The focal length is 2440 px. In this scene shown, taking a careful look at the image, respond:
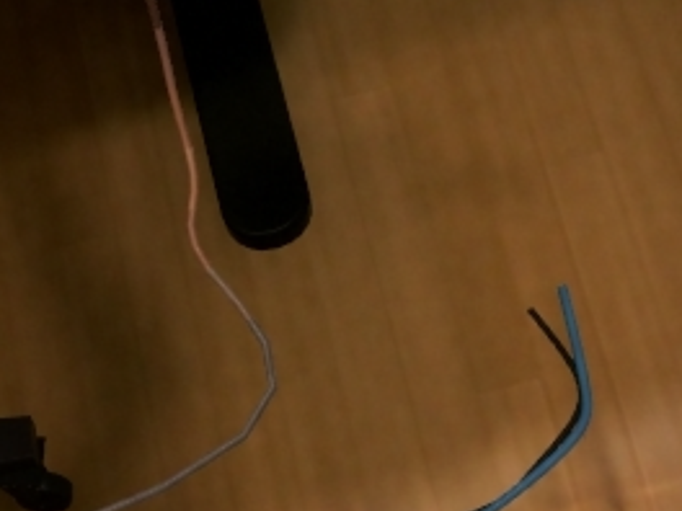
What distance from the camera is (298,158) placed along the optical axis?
2.267 m

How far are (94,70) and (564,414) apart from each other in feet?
1.970

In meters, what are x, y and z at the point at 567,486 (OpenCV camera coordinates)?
(0.192, 0.197, 2.091)

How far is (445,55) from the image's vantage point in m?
2.335

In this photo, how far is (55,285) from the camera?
7.452 feet

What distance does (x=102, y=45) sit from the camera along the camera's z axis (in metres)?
2.404

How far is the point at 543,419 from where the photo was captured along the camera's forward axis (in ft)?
6.976

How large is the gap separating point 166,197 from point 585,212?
1.289ft

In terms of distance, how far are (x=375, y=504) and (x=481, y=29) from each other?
501mm

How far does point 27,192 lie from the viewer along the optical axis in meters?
2.329

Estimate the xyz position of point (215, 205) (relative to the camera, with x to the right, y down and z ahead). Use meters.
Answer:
(-0.117, -0.047, 2.289)

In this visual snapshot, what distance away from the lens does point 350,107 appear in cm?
232.2

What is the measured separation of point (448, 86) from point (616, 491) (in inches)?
17.67

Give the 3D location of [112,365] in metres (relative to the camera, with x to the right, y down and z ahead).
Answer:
(-0.208, 0.100, 2.219)

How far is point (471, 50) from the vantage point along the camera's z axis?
91.86 inches

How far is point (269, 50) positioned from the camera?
233.4 cm
